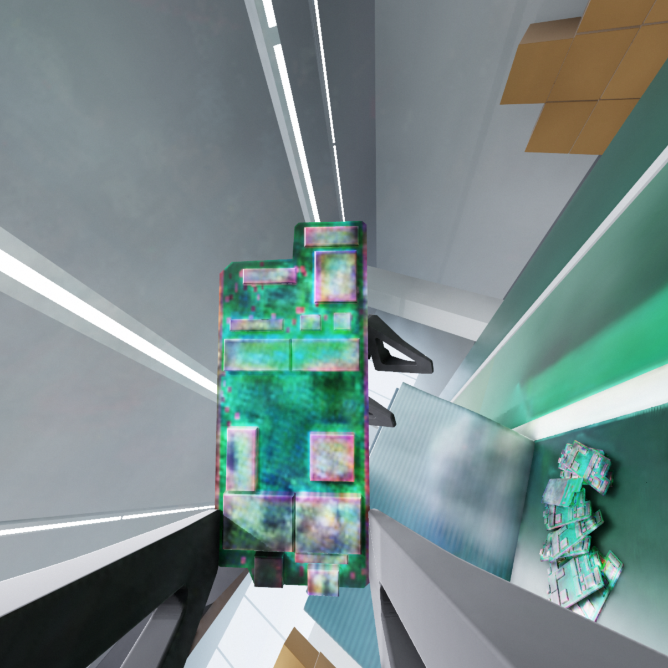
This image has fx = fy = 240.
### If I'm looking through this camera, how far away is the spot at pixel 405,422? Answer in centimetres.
52.0

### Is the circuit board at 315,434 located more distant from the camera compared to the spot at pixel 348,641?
No.

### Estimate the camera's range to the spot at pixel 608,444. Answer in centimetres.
31.4

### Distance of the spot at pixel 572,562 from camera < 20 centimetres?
No.

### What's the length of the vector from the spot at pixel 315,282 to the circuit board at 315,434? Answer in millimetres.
38

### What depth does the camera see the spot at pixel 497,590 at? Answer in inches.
1.0

